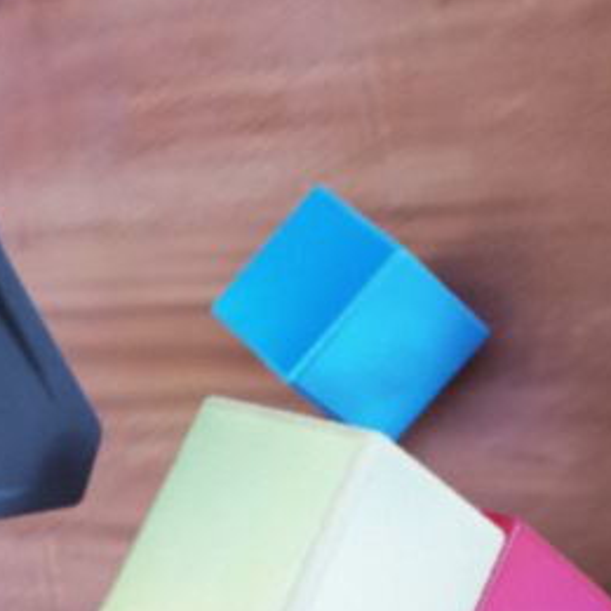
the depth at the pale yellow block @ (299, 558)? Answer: 18.5 cm
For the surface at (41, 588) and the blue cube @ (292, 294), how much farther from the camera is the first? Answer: 4.5 cm
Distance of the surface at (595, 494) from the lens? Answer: 27.8 cm
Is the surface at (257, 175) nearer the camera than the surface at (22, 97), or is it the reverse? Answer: the surface at (257, 175)
